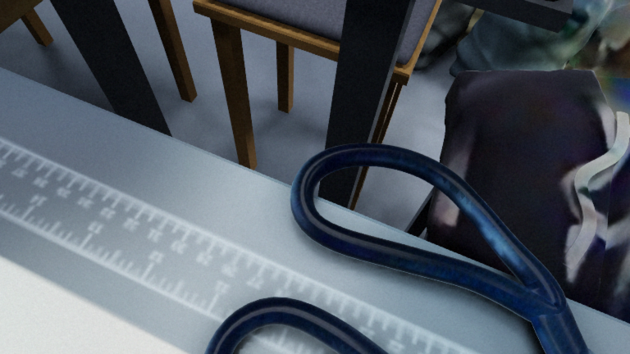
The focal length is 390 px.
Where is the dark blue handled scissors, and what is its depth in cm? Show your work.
Location: (540, 301)
Edge pixels: (301, 166), (563, 291)
Span in the image = sqrt((563 - 301)^2 + (291 - 166)^2) = 290 px
True span ≈ 9.4 cm
Depth = focal length * true span / span in the image = 390 * 9.4 / 290 = 12.6 cm
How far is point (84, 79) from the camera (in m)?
1.093
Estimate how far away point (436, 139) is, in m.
1.060
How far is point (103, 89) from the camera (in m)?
0.526
